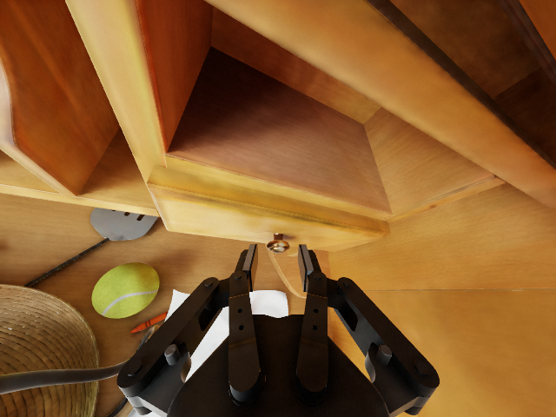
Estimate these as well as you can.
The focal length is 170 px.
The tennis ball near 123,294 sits 19 centimeters from the camera.
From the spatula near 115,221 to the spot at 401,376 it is 37 centimeters.
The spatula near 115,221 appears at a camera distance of 26 centimeters.
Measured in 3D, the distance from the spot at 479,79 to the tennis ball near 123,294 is 46 centimeters.
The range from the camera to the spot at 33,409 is 16 centimeters.
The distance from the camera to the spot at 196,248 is 31 centimeters.
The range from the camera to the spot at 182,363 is 8 centimeters.
